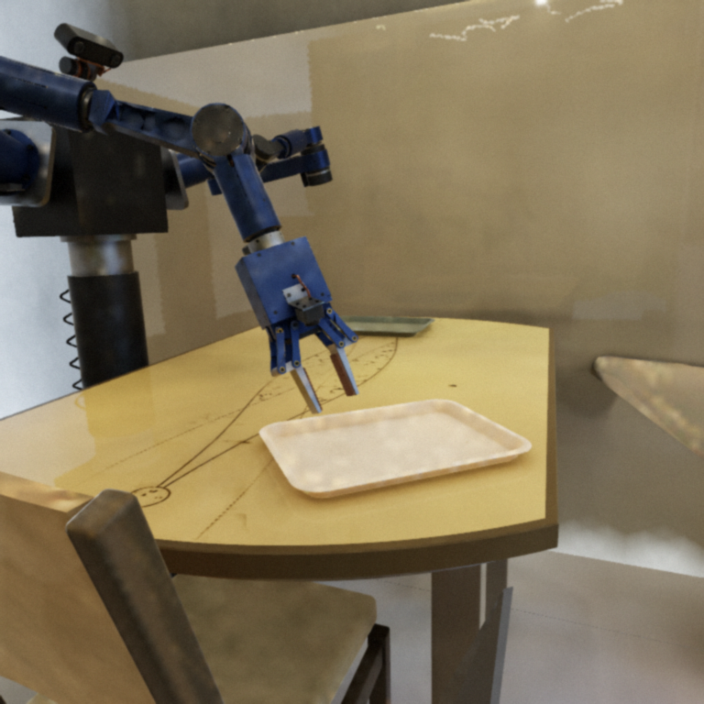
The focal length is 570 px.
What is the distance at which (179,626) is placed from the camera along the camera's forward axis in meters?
0.399

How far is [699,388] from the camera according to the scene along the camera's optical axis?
158.6cm

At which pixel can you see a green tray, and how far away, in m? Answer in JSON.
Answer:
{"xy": [363, 325], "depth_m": 1.644}

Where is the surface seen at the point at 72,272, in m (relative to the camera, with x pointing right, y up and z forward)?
(-0.644, 0.183, 1.310)

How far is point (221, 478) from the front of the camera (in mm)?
666

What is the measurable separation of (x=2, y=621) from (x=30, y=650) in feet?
0.125

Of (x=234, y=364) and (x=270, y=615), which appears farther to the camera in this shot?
(x=234, y=364)

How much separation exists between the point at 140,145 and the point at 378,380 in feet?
2.658

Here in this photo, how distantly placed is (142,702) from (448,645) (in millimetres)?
480

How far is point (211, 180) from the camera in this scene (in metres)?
1.643

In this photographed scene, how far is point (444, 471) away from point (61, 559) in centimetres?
40.6

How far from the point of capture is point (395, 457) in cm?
70.6

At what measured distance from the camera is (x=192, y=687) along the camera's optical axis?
41.6 centimetres

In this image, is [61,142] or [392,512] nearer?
[392,512]

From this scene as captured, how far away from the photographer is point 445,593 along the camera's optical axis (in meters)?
0.790

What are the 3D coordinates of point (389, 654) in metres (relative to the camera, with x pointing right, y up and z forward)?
(0.059, -0.481, 0.902)

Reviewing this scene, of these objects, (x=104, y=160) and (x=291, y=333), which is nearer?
(x=291, y=333)

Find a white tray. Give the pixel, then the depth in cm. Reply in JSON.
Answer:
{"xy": [412, 455], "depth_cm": 71.2}

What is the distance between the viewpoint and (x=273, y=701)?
2.314ft
